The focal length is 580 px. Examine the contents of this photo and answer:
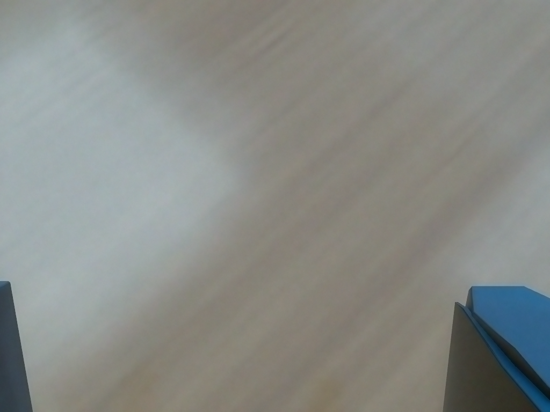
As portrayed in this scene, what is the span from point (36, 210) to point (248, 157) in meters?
0.053

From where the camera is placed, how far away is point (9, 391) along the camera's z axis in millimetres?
70

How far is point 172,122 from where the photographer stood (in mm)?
152

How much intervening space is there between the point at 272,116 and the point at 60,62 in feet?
0.192

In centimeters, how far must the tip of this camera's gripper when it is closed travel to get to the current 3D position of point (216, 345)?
6.0

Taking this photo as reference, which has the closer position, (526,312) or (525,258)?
(526,312)

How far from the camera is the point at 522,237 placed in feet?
0.482

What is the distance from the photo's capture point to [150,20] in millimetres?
162

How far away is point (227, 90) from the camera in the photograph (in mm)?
156

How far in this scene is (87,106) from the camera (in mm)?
152

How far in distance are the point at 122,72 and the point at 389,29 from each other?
0.075 meters

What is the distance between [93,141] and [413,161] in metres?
0.083

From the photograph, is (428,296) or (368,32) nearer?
(428,296)

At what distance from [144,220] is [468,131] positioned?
0.088m

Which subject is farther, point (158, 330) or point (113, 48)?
point (113, 48)

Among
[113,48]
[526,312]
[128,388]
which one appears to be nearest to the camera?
[526,312]

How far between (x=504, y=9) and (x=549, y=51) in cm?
1.8

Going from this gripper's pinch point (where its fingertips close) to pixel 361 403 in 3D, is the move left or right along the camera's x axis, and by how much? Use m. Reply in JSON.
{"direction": "right", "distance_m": 0.025}

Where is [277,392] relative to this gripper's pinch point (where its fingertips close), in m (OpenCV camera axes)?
(0.007, 0.025, 0.055)

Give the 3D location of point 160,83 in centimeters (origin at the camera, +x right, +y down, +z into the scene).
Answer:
(-3.1, -3.3, 15.6)

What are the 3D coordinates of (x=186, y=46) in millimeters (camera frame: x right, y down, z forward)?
(-24, -44, 160)

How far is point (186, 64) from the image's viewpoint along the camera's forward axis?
0.158m

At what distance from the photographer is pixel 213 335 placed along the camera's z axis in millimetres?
134

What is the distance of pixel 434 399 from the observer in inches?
5.20

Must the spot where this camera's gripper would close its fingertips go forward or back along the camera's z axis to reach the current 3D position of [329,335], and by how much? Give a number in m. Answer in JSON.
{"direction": "forward", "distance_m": 0.060}

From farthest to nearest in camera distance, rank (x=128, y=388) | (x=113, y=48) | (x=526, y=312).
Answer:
(x=113, y=48) > (x=128, y=388) > (x=526, y=312)

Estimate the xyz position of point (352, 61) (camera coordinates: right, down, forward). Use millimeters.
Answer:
(21, -40, 162)
